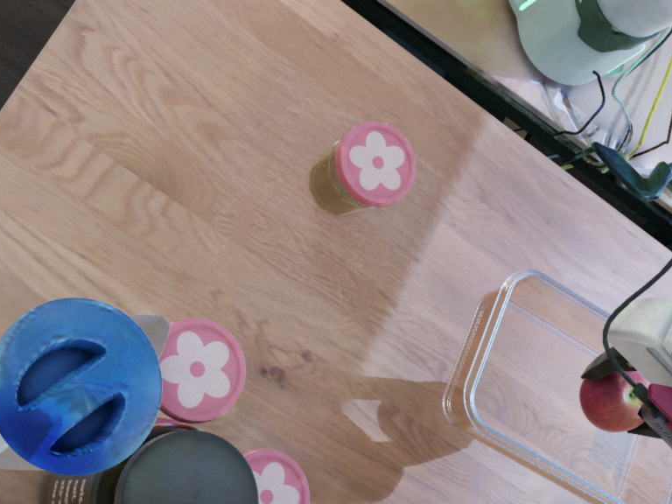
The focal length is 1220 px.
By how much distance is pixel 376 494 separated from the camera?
4.051ft

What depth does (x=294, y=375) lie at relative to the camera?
4.000 feet

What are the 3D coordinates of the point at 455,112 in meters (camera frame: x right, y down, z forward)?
(0.133, -0.156, 1.362)

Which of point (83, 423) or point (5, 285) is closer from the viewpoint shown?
point (83, 423)

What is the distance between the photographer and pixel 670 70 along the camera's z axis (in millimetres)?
1654

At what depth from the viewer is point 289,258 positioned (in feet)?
4.069

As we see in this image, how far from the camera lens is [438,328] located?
4.271ft

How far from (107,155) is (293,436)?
1.088ft

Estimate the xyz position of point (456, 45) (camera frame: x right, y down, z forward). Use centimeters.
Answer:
(15.2, -26.2, 154.9)

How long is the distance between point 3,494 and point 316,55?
553mm

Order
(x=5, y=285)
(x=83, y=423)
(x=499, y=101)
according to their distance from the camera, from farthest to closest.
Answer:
(x=499, y=101), (x=5, y=285), (x=83, y=423)

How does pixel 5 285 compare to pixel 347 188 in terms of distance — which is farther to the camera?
pixel 347 188

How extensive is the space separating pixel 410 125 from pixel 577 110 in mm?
366

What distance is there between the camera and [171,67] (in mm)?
1222

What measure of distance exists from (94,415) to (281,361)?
0.344 metres

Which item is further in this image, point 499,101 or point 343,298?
point 499,101

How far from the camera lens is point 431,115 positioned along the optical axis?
1.348 m

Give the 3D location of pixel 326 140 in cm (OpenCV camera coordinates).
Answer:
(-1.0, -11.8, 128.4)

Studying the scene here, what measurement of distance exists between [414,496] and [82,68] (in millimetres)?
545

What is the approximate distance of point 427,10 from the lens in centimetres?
154.0

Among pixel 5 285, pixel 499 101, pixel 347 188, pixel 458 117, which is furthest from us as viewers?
pixel 499 101

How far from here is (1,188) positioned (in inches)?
44.27

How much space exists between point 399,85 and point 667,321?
1.371 ft
